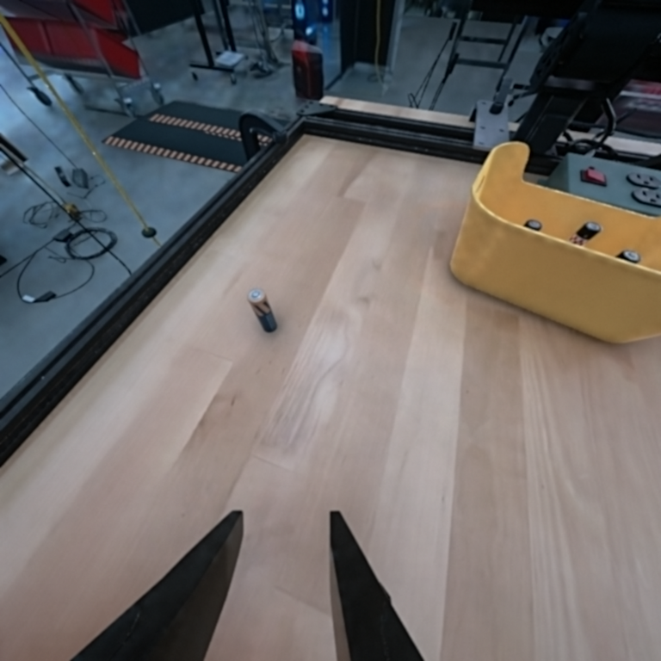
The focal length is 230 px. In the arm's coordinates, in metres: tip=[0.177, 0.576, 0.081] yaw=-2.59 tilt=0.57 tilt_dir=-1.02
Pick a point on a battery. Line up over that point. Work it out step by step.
Battery: at (588, 231)
Spot straight below the gripper: (304, 495)
Offset right in the picture ~ 0.254 m
Offset up in the picture ~ 0.205 m
Picture right, in the arm's axes = (cos(yaw), sin(yaw)) = (cos(-2.59), sin(-2.59)) = (-0.852, -0.524)
Picture up, in the arm's axes = (-sin(yaw), cos(yaw)) = (0.524, -0.852)
Move = offset right * picture right + offset up * picture up = 0.254 * (-0.852, -0.524) + 0.205 * (0.524, -0.852) = (-0.109, -0.308) m
Goal = tip + move = (0.177, 0.576) + (-0.109, -0.308) = (0.068, 0.268) m
Distance to move = sqrt((-0.109)**2 + (-0.308)**2) = 0.327 m
Lined up already (within 0.02 m)? 0.327 >= 0.02, so no
